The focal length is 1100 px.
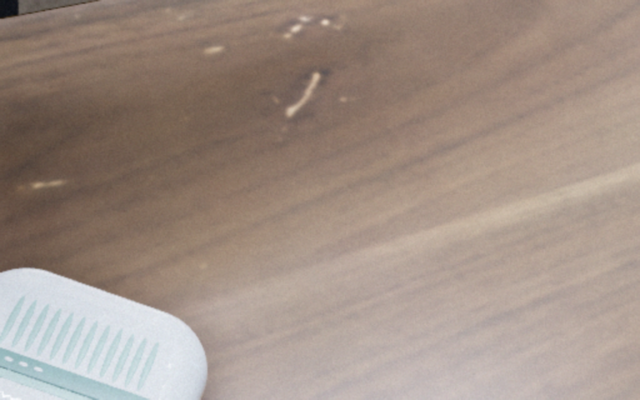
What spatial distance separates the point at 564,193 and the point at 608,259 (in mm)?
25

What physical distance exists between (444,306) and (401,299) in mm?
12

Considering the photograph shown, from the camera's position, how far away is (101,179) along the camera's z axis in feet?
0.995

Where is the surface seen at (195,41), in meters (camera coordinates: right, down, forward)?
(-0.038, -0.049, 0.339)

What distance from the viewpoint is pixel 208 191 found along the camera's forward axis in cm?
30.8

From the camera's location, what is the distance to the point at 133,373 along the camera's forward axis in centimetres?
25.0

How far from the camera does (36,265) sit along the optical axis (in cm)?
28.4

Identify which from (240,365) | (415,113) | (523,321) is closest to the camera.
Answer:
(240,365)

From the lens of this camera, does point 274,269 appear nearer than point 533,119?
Yes

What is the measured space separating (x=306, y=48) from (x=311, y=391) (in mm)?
118

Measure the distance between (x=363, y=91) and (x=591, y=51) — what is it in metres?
0.087

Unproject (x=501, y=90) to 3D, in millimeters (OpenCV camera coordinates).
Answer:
(59, -35, 355)

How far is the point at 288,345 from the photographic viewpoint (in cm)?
28.7

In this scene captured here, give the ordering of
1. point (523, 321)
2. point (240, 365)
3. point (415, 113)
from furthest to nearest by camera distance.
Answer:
1. point (415, 113)
2. point (523, 321)
3. point (240, 365)

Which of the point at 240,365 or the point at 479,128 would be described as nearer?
the point at 240,365

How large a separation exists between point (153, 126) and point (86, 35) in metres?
0.039

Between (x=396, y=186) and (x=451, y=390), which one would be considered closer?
(x=451, y=390)

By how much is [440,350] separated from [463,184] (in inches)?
2.27

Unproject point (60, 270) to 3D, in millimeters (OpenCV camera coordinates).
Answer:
(-67, 18, 285)

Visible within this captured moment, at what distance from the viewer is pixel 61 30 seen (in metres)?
0.330

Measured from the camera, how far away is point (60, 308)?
0.839ft

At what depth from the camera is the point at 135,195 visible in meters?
0.303

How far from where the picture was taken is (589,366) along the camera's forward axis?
0.993 feet
